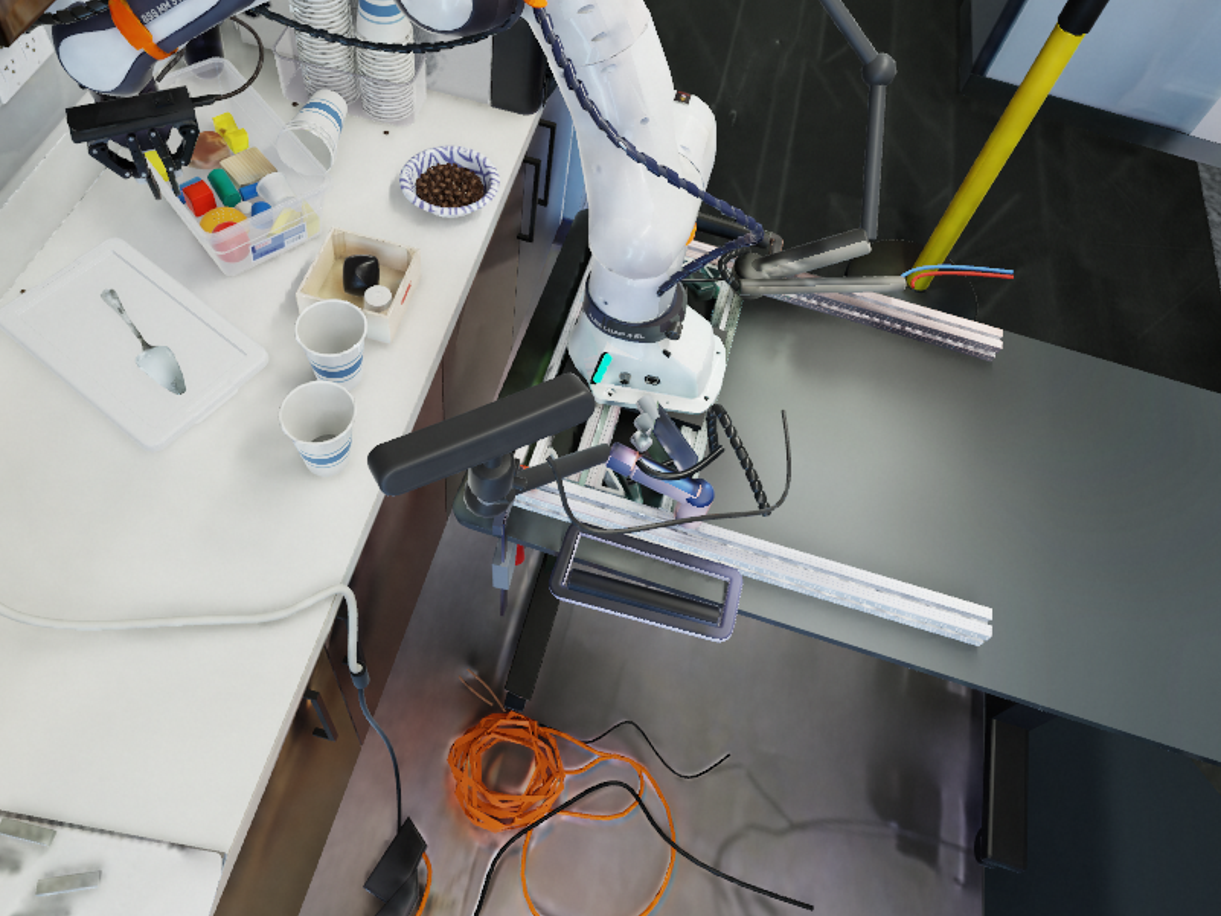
<question>camera to the white lid at pixel x=153, y=413 distance pls
Use feet.</question>
<answer>4.0</answer>
<question>What's the actual width of the white lid at pixel x=153, y=413 (feet)?</question>
<answer>0.7</answer>
